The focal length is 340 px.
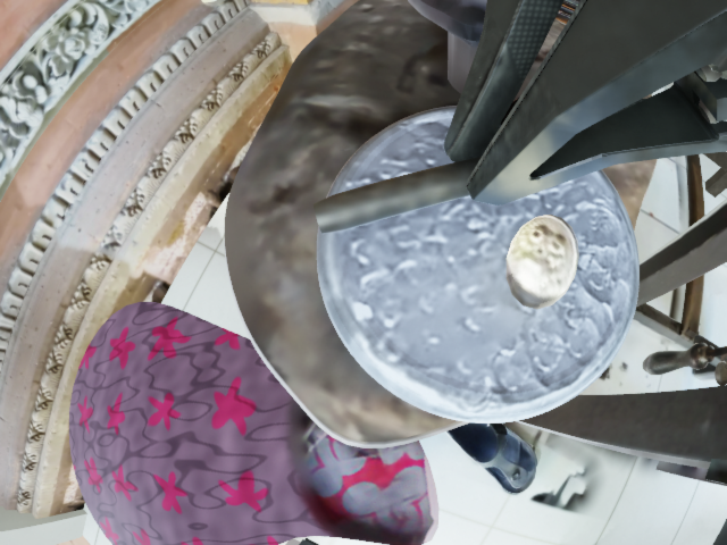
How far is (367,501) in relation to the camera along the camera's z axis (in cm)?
22.2

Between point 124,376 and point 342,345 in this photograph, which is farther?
point 124,376

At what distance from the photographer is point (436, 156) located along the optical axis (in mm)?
103

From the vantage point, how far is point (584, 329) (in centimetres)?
8.0

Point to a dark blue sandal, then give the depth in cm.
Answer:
(519, 472), 55.2 cm

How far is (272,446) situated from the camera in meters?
0.239

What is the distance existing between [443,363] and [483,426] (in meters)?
0.639

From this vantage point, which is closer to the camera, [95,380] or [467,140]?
[467,140]

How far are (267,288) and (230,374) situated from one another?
19.7cm

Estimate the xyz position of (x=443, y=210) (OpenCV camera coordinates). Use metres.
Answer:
(0.023, -0.018, 0.096)

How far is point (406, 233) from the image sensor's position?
0.095 meters

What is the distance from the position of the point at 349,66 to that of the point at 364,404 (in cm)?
14.6

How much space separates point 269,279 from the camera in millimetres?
119

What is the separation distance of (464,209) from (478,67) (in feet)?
0.141

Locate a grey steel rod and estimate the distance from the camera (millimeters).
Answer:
(395, 193), 81 millimeters

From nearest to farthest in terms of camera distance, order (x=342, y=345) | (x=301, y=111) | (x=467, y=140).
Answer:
(x=467, y=140) → (x=342, y=345) → (x=301, y=111)

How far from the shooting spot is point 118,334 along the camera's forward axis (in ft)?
1.021

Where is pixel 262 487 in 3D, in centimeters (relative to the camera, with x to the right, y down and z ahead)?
(-8.2, 17.6, 23.0)

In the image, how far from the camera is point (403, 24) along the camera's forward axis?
147 mm
